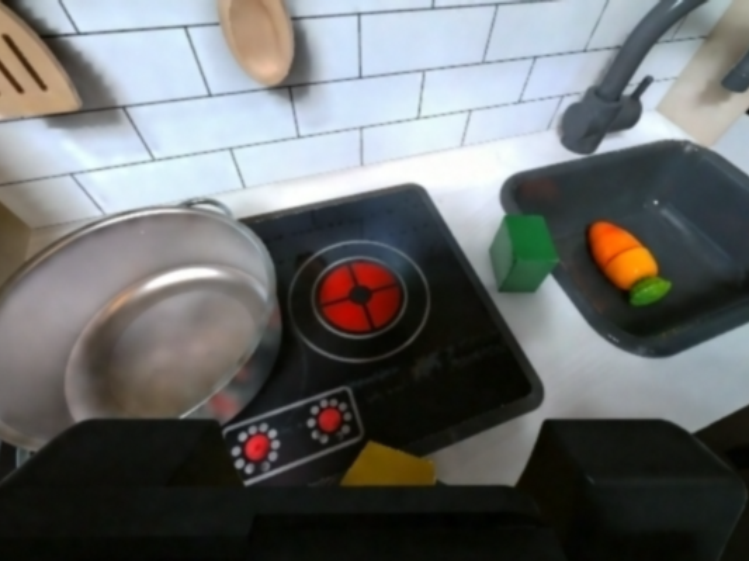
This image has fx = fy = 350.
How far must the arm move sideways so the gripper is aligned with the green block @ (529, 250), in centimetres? 9.1 cm to the right
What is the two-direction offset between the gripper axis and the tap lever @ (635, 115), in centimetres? 23.2 cm to the right; 16.5 cm up
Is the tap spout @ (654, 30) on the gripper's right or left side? Right
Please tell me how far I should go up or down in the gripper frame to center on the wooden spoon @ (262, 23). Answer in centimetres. 19.4 cm up
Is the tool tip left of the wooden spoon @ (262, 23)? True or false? False
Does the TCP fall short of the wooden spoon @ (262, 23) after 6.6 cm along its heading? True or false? True
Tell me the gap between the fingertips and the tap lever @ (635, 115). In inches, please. 14.5 in
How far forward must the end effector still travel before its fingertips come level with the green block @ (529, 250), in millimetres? 95 mm
